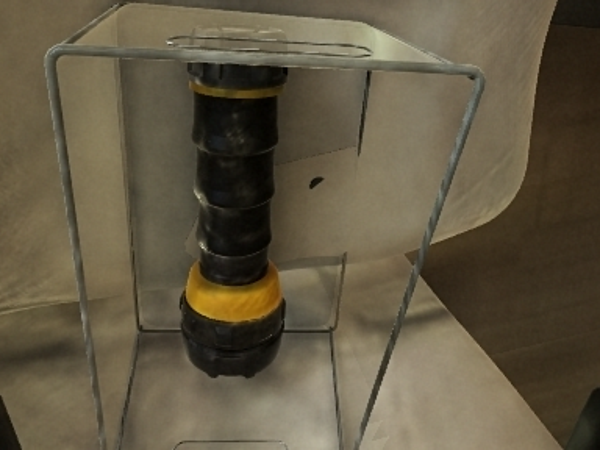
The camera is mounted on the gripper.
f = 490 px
**Question:** I'm checking: the spot at pixel column 224, row 116 further than 5 inches from the camera? Answer yes or no.
**Answer:** Yes.

**Question:** the depth at the spot at pixel column 3, row 427?
**Answer:** 2.7 inches.

**Question:** Find the depth of the spot at pixel column 217, row 202.
**Answer:** 10.2 inches.

